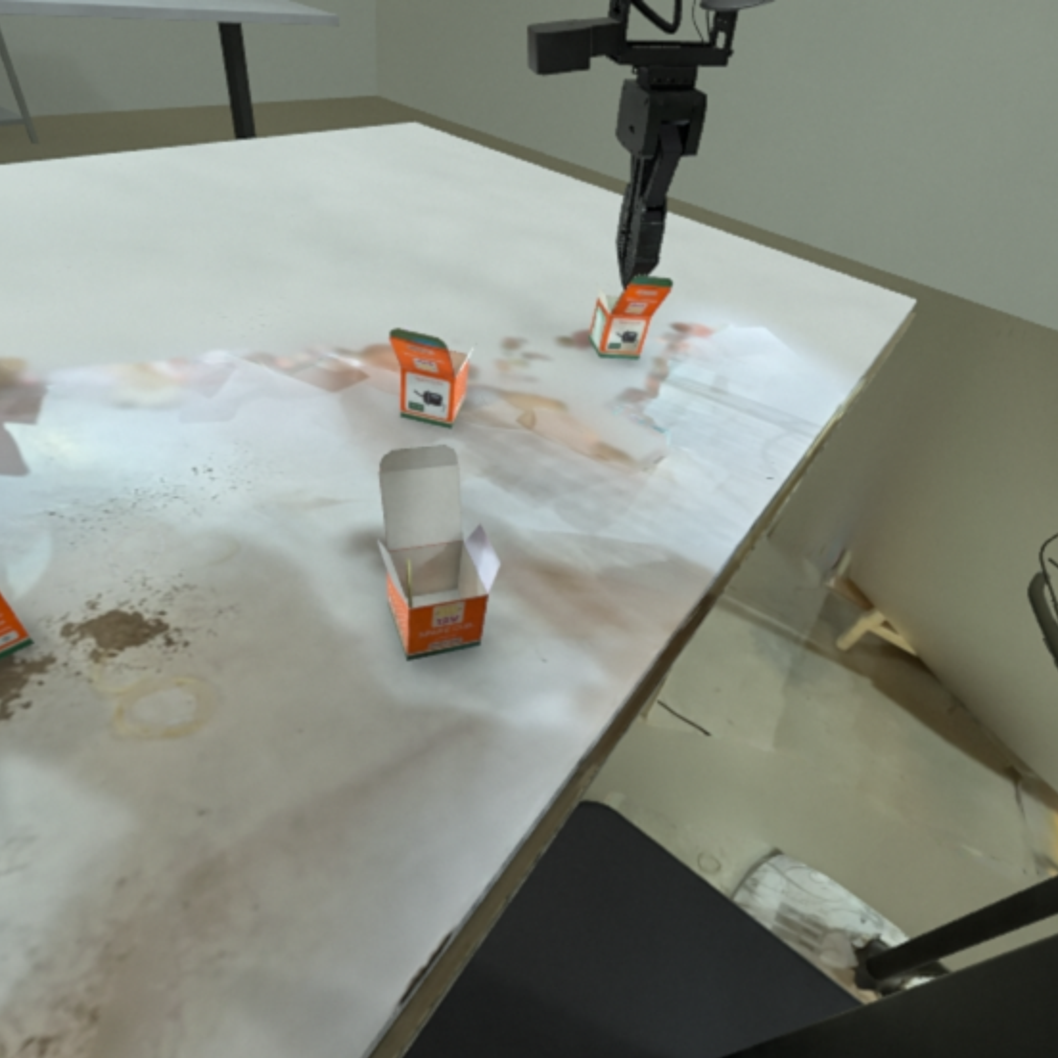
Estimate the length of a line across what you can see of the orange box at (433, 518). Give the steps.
Actual span ≈ 12.3 cm
Edges: (422, 446), (454, 651)
Span in the image = √((454 - 422)² + (651 - 446)²) = 207 px
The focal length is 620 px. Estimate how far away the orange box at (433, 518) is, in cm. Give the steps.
Distance from the camera = focal length × actual span / span in the image = 620 × 12.3 / 207 = 36.8 cm
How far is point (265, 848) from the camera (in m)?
0.29
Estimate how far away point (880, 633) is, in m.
1.75
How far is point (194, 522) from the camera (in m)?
0.43
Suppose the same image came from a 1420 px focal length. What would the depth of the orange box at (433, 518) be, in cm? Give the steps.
Distance from the camera = focal length × actual span / span in the image = 1420 × 12.3 / 207 = 84.4 cm
